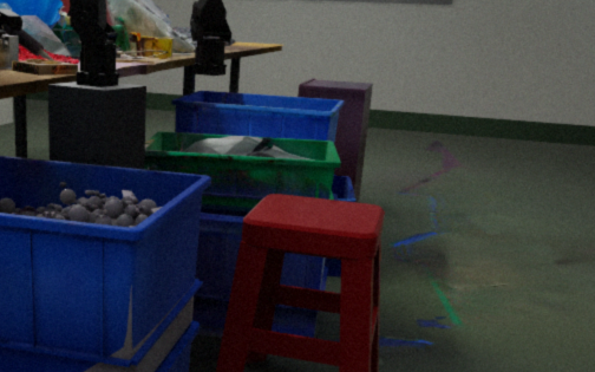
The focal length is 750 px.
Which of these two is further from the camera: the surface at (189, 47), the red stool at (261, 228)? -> the surface at (189, 47)
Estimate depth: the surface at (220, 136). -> 7.8 ft
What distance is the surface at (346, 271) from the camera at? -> 5.0 ft
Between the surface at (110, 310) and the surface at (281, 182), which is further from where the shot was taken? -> the surface at (281, 182)
